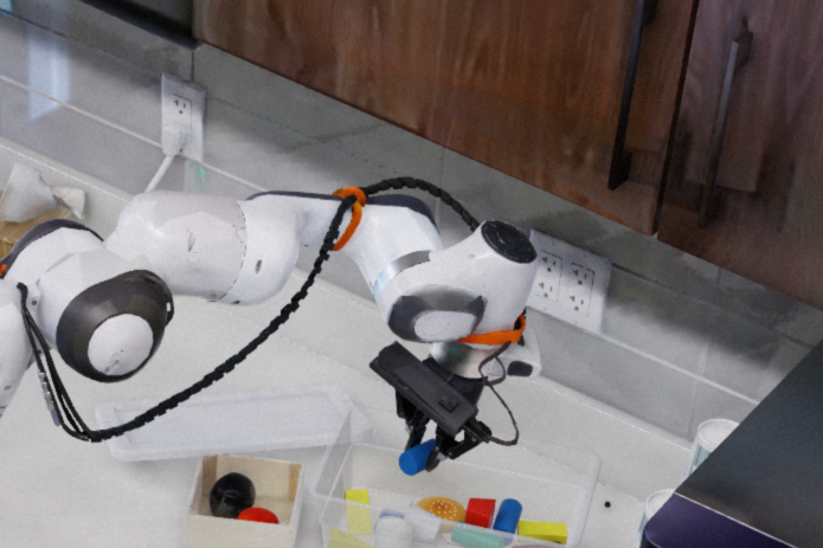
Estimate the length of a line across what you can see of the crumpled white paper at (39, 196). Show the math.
Real size ~ 6.6 cm
Endpoints: (39, 169), (39, 216)
Apparent size = 216 - 169 = 47 px
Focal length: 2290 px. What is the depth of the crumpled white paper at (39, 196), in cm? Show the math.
Depth = focal length * real size / apparent size = 2290 * 6.6 / 47 = 321.6 cm
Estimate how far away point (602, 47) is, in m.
2.296
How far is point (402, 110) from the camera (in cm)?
247.7
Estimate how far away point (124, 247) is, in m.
2.291
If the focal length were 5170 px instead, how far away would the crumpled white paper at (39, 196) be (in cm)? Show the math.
Depth = focal length * real size / apparent size = 5170 * 6.6 / 47 = 726.0 cm
